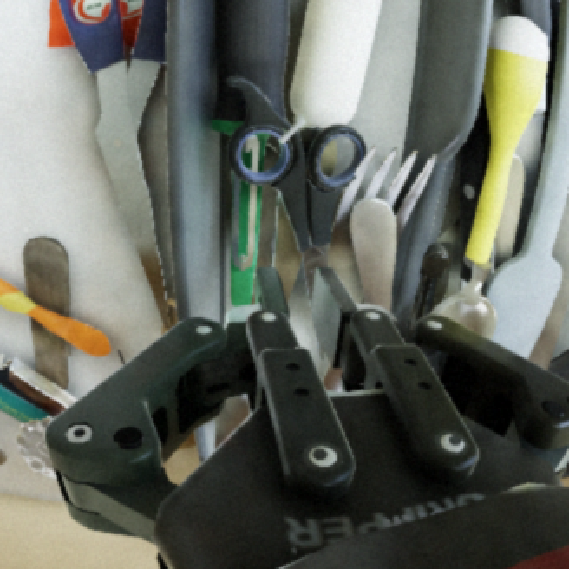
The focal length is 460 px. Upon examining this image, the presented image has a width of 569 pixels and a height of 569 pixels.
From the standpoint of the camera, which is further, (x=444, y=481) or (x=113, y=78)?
(x=113, y=78)

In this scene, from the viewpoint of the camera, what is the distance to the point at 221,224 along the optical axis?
22.1cm

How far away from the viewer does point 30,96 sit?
0.595 feet

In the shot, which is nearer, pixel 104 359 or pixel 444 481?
pixel 444 481

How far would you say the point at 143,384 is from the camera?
0.311 feet

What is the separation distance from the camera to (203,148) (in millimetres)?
180

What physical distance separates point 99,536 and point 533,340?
0.375 meters

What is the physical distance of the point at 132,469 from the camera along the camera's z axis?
2.98 inches

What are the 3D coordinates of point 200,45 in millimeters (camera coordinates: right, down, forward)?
(-28, -89, 153)

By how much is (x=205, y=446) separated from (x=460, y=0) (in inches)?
10.13

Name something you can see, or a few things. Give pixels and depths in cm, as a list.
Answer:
- yellow handled utensil (514,66): 15.6 cm
- grey spatula (526,287): 23.4 cm

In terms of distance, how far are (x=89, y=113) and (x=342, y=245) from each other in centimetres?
14.0

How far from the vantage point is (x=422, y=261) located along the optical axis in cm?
23.4

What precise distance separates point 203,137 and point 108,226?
0.079 meters

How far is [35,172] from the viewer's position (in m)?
0.202

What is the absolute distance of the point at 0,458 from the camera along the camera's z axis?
26.8 cm

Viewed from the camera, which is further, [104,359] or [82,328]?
[104,359]

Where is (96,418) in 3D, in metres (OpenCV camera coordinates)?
(-0.037, 0.027, 0.083)
